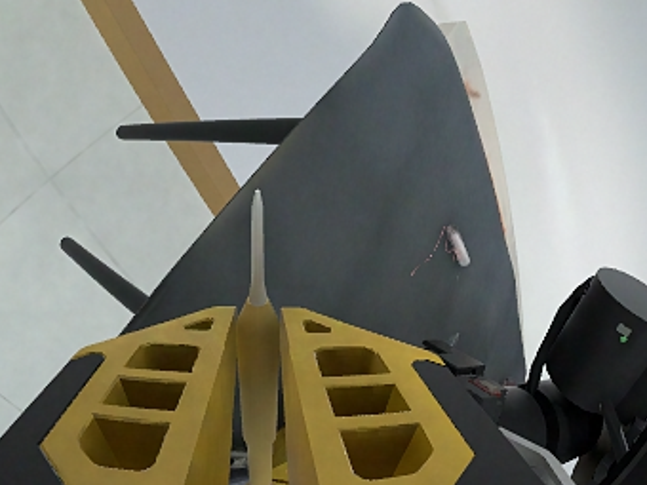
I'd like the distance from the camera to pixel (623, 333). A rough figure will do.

Estimated at 7 in.

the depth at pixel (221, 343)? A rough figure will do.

Roughly 3 in from the viewpoint.

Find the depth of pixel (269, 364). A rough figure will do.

Somewhere near 4 in.

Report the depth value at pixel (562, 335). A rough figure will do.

Around 8 in.

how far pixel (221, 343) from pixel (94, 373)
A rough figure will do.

That's roughly 1 in.

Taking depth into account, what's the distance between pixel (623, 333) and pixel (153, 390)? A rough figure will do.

Best guess: 8 in.

